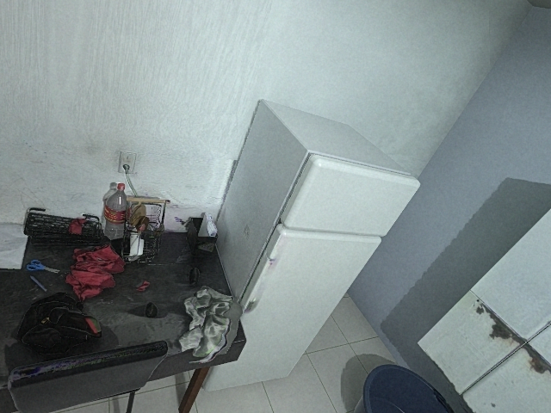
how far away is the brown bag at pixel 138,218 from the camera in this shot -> around 1.57 meters
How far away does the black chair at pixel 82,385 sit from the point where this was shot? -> around 1.08 meters
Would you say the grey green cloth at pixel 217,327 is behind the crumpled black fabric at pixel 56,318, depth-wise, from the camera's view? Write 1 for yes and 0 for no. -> 1
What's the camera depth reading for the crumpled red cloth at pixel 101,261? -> around 1.53 meters
